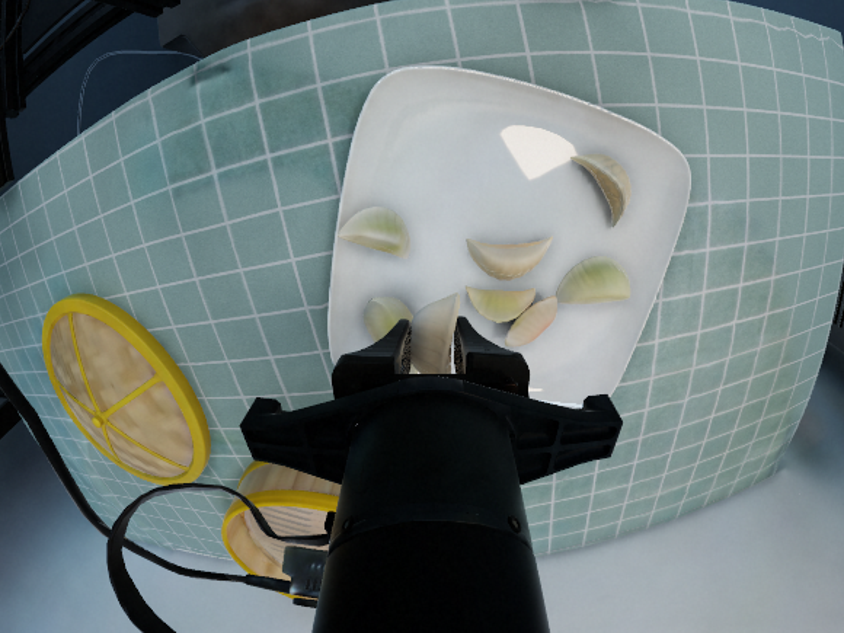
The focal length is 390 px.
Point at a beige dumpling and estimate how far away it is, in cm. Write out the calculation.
Position in the image: (526, 253)
Edges: (473, 260), (542, 257)
Size in pixels = sqrt((542 - 473)^2 + (260 - 257)^2) = 69 px
Real size: about 4.7 cm
Depth = focal length * real size / size in pixels = 390 * 4.7 / 69 = 26.6 cm
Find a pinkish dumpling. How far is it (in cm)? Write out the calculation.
Position in the image: (542, 312)
Edges: (509, 346), (557, 298)
Size in pixels = sqrt((557 - 509)^2 + (346 - 298)^2) = 68 px
Real size: about 4.7 cm
Depth = focal length * real size / size in pixels = 390 * 4.7 / 68 = 27.0 cm
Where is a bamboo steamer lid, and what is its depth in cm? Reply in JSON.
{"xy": [117, 397], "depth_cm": 29.7}
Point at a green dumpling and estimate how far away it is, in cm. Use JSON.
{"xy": [588, 277], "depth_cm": 25.5}
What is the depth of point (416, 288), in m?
0.28
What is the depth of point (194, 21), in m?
0.60
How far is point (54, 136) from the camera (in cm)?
88.6
